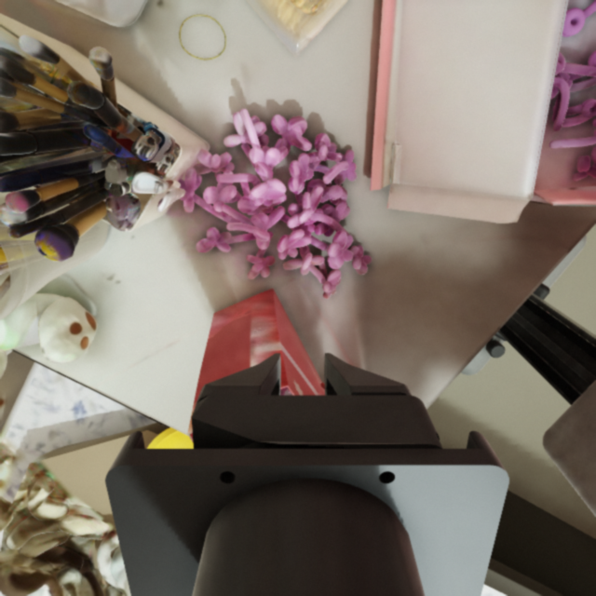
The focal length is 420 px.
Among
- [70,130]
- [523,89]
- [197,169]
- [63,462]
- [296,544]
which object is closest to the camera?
[296,544]

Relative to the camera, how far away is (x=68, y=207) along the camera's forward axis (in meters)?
0.308

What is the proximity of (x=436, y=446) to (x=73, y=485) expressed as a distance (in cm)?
84.6

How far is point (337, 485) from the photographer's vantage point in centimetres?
10.3

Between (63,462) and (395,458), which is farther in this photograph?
(63,462)

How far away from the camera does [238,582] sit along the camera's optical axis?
8.4 centimetres

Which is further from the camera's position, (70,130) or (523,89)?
(523,89)

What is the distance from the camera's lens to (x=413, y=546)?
11.3 cm

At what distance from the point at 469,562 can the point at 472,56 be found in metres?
0.373

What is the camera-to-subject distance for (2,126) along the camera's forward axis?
0.272 m

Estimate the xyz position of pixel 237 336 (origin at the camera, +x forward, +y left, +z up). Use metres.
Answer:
(0.373, 0.055, -0.035)

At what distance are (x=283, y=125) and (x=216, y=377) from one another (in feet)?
0.781

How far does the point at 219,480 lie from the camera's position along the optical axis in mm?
105

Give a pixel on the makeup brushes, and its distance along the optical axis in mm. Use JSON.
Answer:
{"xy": [63, 191], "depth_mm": 304}

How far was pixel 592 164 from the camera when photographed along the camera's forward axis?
413 mm

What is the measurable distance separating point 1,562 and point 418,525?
0.920 m

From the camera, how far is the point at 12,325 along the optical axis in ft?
1.412

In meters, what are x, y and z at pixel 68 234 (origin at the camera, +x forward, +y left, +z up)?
(0.296, 0.164, 0.046)
